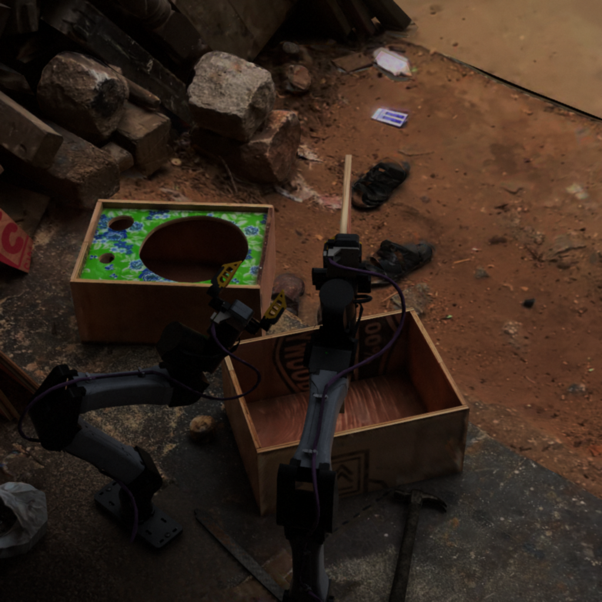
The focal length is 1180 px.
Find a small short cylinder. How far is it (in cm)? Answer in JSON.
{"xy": [205, 430], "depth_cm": 251.4}
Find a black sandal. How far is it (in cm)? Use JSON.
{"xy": [382, 256], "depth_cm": 342.7}
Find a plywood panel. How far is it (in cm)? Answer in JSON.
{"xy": [346, 227], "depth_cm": 207.5}
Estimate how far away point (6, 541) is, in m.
2.273
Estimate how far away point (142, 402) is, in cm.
215.6
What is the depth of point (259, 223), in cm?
283.0
